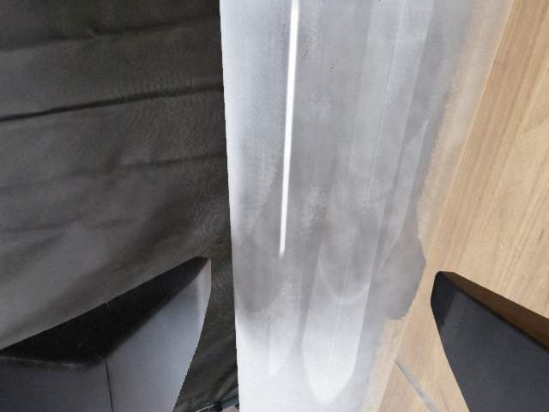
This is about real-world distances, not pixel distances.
Prompt: For the log: distance between pixel (393, 283) and pixel (145, 69)? Round it. Tell me briefly.
Response: Somewhere around 22 inches.

Prompt: How far from the camera would you say pixel (112, 109) is? Round it. Tell me briefly.
Response: 22 inches.

Prompt: I want the one farther from the camera, pixel (449, 90) or pixel (202, 193). Tell me briefly.
Response: Pixel (202, 193) is further away.

Prompt: Camera distance of pixel (145, 69)? Round it. Tell me briefly.
Response: Pixel (145, 69) sits about 21 inches away.

Prompt: 1 inch: is pixel (393, 283) farther than that from the camera?
Response: yes

Prompt: What's the as-the-crow-flies distance from pixel (449, 90) to pixel (202, 193)? Round it. Tell me briefly.
Response: About 26 inches apart.

Prompt: Estimate the distance that separates pixel (112, 109) and pixel (177, 124). Round it. Tell me briefly.
Response: Approximately 4 inches.

